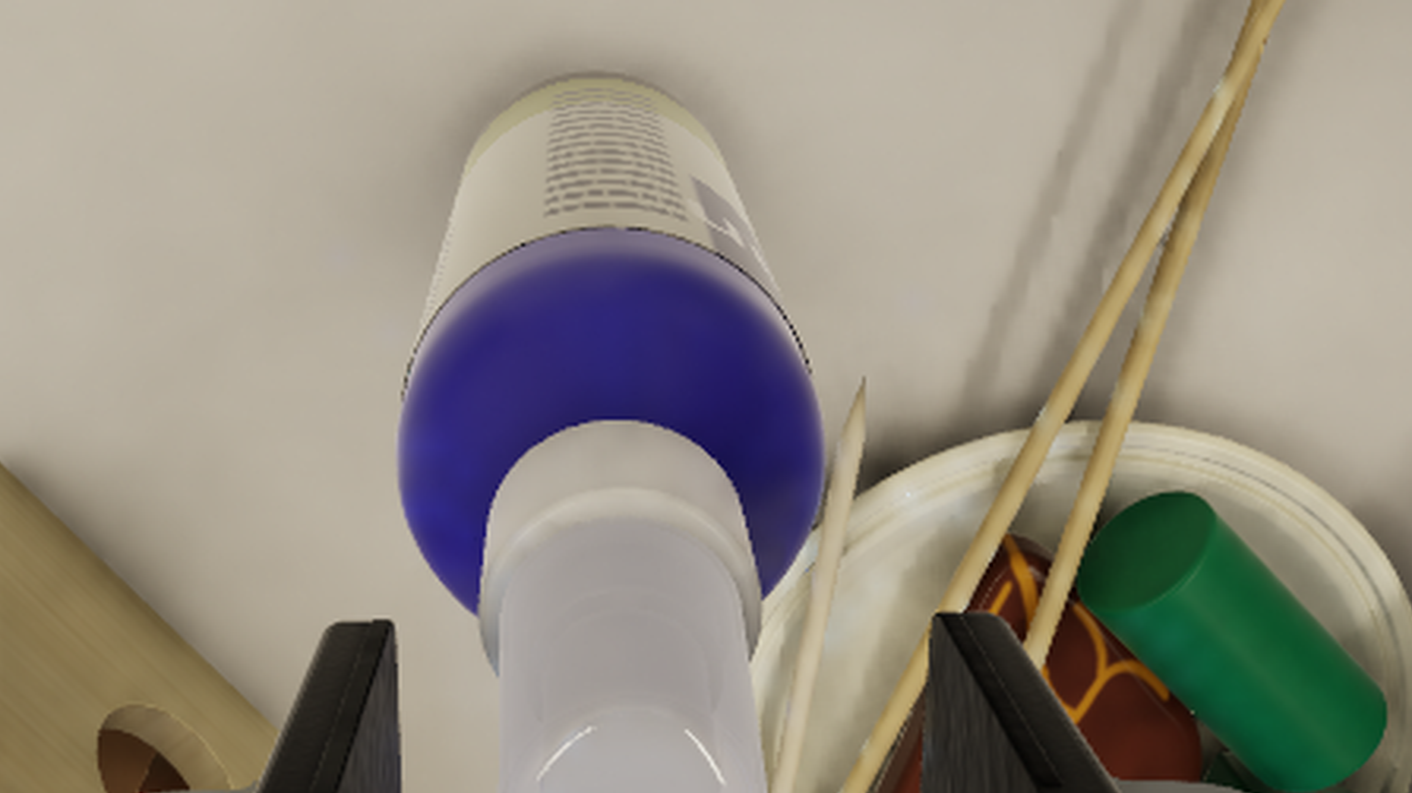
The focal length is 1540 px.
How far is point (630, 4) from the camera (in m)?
0.27
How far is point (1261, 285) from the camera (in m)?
0.29
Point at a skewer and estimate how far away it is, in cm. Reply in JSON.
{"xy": [1170, 191], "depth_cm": 25.7}
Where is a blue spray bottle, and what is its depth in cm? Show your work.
Pixel: (649, 390)
Opposite edges: (404, 379), (808, 359)
Apparent size = sqrt((808 - 404)^2 + (379 - 359)^2) = 404 px
True size ≈ 4.3 cm
Distance from the camera = focal length * true size / apparent size = 1540 * 4.3 / 404 = 16.4 cm
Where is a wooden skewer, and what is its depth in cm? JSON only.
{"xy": [1072, 554], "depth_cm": 28.4}
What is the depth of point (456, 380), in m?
0.16
